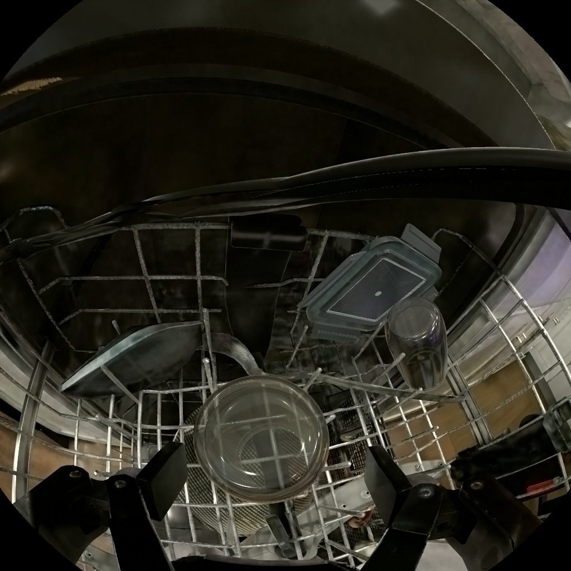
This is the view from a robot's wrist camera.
<question>Can you tell if the spot at pixel x=521, y=392 is more than 8 cm away from the camera?</question>
<answer>yes</answer>
<question>how far between the spot at pixel x=163, y=486 and the spot at pixel x=284, y=255
Report lengths in centimeters.</question>
<answer>20.5</answer>
<question>Of the spot at pixel x=451, y=139 and the food container at pixel x=373, y=271, which lies nearer to the camera?</question>
<answer>spot at pixel x=451, y=139</answer>
<question>Depth reading at the spot at pixel x=129, y=132? Report lengths in centimeters.</question>
<answer>38.1</answer>
<question>Hey, which is nearer the camera, the spot at pixel x=163, y=486 or the spot at pixel x=284, y=255?</question>
<answer>spot at pixel x=163, y=486</answer>
<question>From the camera, how far is the spot at pixel x=197, y=67? Report lengths in centimeters.</question>
<answer>7.0</answer>
